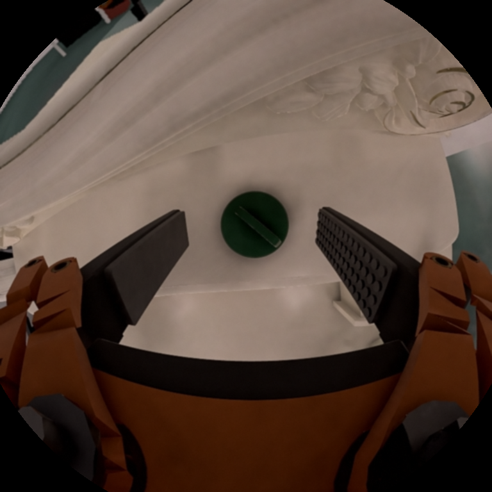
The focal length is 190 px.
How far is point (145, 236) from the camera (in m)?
0.06
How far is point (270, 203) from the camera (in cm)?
14.7
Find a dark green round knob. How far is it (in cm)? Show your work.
Position in the image: (244, 230)
Opposite edges: (220, 224), (288, 224)
Size in the image = 288 - 220 = 68 px
True size ≈ 5.4 cm
Distance = focal length · true size / size in the image = 190 · 5.4 / 68 = 15.1 cm
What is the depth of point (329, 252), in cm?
8.3
